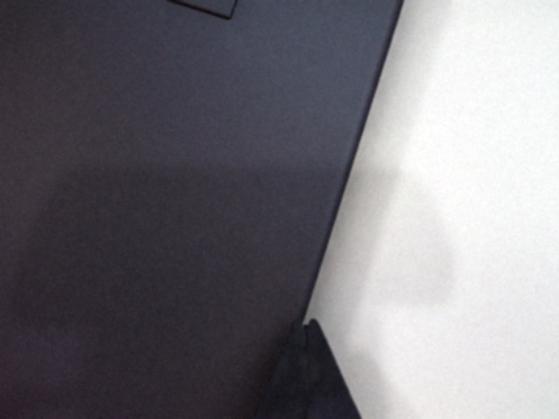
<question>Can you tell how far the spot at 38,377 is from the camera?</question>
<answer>10.7cm</answer>
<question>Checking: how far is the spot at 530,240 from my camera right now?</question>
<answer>12.5cm</answer>
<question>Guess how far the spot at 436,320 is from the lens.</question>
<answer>12.3cm</answer>
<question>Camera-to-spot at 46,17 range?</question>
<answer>11.8cm</answer>
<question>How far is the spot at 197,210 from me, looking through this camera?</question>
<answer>11.2cm</answer>
